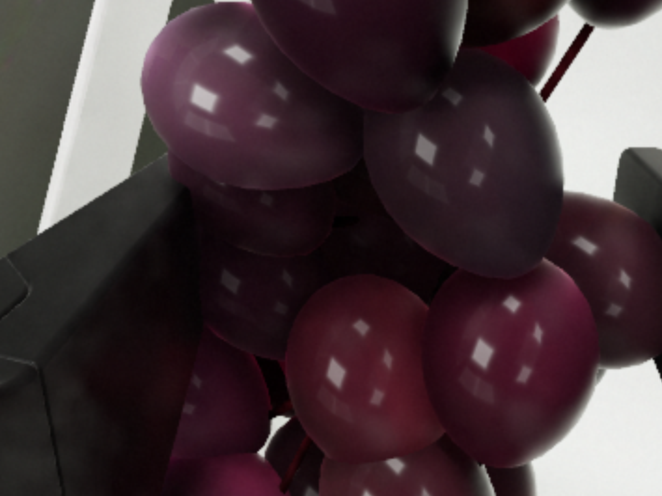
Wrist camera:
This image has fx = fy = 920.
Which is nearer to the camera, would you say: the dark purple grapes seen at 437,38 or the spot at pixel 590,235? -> the dark purple grapes seen at 437,38
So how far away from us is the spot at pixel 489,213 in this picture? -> 7.6 cm
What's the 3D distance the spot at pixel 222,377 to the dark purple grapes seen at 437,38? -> 5.6 cm
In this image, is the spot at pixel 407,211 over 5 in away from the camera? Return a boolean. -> false
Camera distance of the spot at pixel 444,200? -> 7.6 cm
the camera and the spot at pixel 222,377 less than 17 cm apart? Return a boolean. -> true
